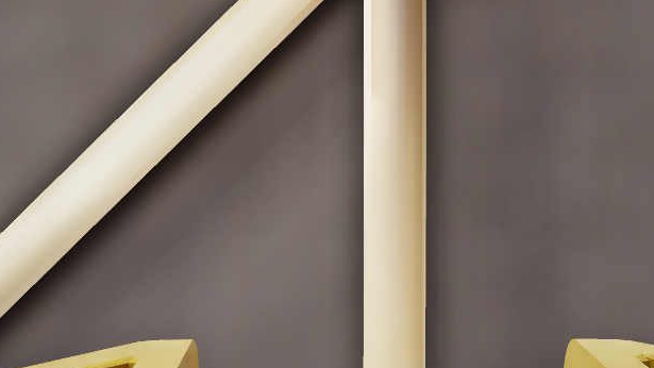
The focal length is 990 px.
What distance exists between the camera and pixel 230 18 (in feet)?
0.43

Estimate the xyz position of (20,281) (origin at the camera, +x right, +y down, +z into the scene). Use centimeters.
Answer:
(-4.0, 1.3, 12.9)

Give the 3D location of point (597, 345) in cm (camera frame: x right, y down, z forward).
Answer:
(2.4, 1.4, 8.7)

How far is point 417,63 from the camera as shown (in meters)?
0.12

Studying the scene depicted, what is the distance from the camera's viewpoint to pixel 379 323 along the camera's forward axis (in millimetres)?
121

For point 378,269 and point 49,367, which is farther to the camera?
point 378,269

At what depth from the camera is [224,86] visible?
0.432 ft

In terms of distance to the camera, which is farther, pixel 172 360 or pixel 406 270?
pixel 406 270

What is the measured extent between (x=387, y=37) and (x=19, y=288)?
5.8 centimetres

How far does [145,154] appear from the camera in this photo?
5.12 inches

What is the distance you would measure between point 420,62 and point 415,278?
1.05 inches

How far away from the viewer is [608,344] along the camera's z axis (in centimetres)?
8.8

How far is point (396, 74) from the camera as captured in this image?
0.12 meters

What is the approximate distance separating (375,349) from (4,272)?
49mm

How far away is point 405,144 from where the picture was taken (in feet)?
0.40
